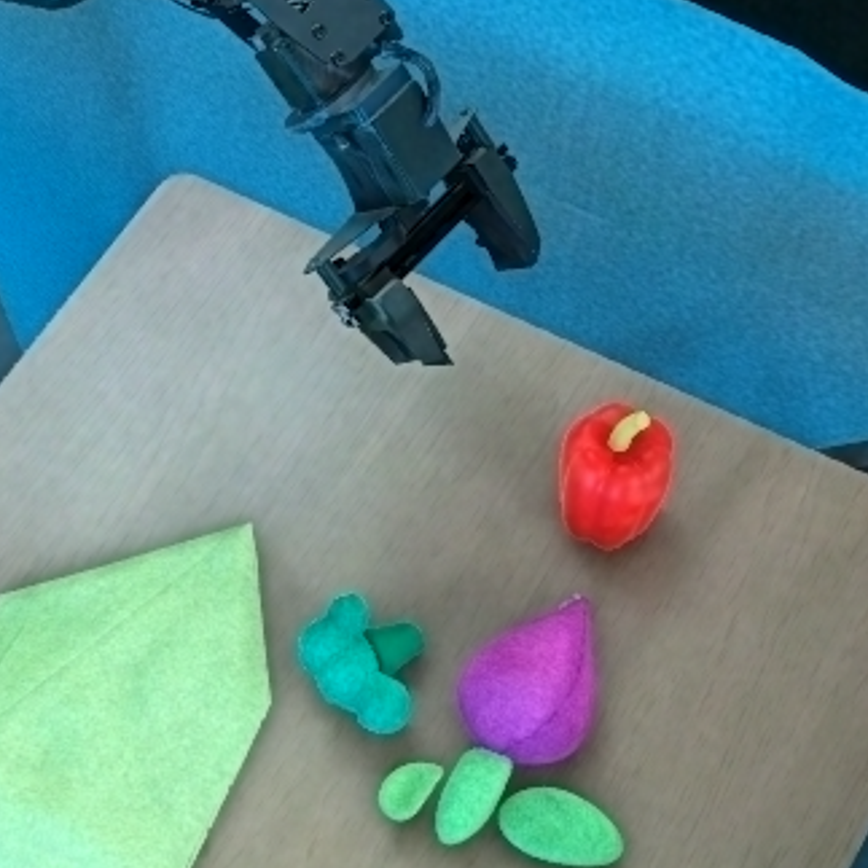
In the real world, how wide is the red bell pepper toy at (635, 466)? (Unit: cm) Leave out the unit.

4.7

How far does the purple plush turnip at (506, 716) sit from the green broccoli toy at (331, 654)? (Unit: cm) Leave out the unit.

7.6

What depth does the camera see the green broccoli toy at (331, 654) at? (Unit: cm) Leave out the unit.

68.9

